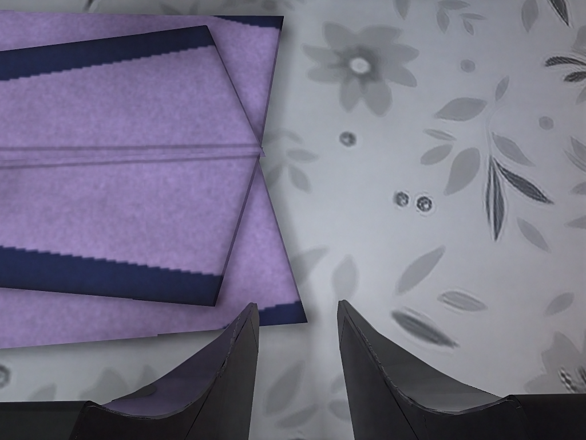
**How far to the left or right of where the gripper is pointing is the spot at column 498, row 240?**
Right by 11.3 cm

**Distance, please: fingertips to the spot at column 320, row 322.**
Around 5.1 cm

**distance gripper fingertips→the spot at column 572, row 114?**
Around 21.6 cm

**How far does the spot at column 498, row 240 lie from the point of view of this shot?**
Around 20.9 cm

